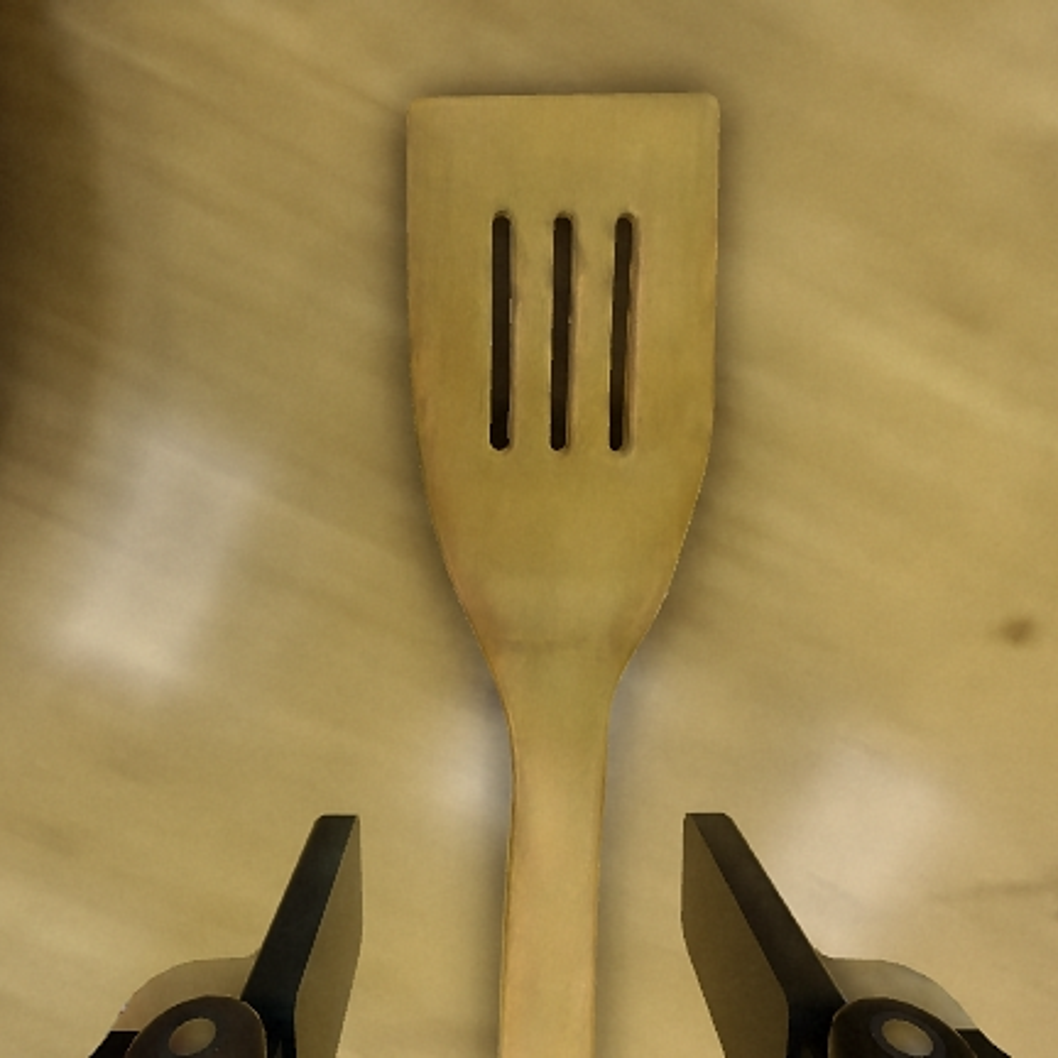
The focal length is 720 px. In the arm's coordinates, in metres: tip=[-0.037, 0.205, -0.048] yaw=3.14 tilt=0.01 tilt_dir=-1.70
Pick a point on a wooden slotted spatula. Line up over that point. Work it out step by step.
Wooden slotted spatula: pixel (557, 628)
Spot straight below the gripper: (513, 762)
Error right in the image ~ 0.009 m
Error up in the image ~ 0.028 m
Image right, in the arm's axes = (cos(yaw), sin(yaw)) = (cos(3.14), sin(3.14)) = (-1.000, 0.002)
Image up, in the arm's axes = (-sin(yaw), cos(yaw)) = (-0.002, -1.000)
Move = error right * image right + error up * image up = 0.009 * (-1.000, 0.002) + 0.028 * (-0.002, -1.000) = (-0.009, -0.028) m
Target = tip + move = (-0.037, 0.205) + (-0.009, -0.028) = (-0.046, 0.177) m
Length of the move = sqrt((-0.009)**2 + (-0.028)**2) = 0.029 m
Lined up to begin with (within 0.02 m)? 0.029 >= 0.02, so no
